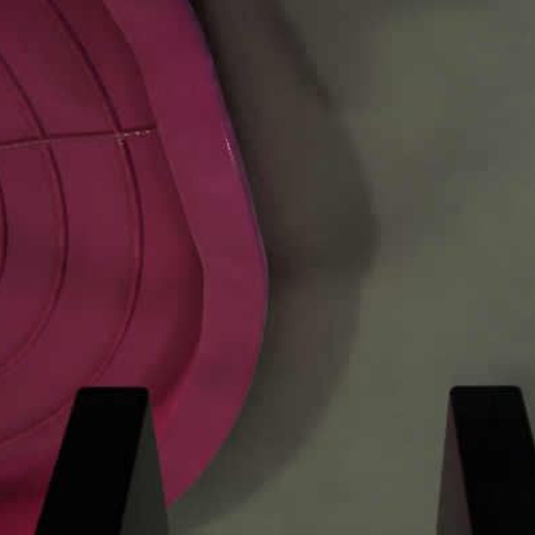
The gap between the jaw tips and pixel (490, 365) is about 7.7 cm.
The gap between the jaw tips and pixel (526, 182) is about 6.7 cm.
